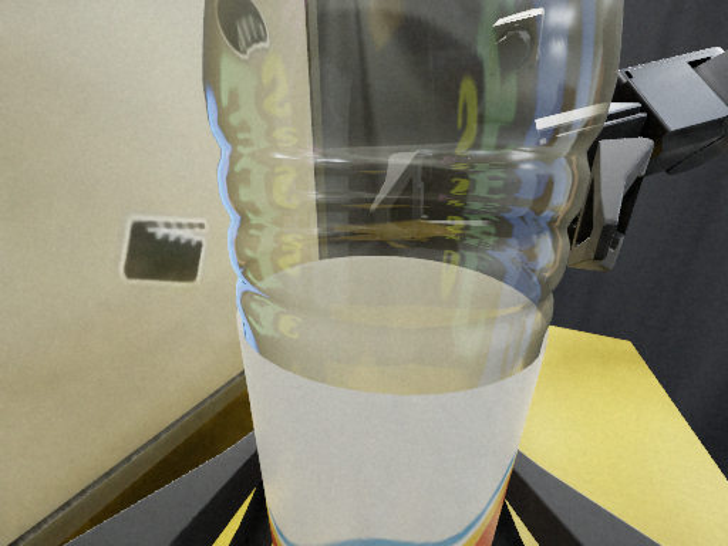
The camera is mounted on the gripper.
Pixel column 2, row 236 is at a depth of 11.3 centimeters.
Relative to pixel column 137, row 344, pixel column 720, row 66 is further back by 12.3 centimeters.
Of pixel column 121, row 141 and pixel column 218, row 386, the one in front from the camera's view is pixel column 121, row 141.
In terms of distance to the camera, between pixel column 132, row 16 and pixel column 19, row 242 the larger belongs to pixel column 132, row 16.
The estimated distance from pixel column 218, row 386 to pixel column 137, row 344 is 7.8 centimeters.
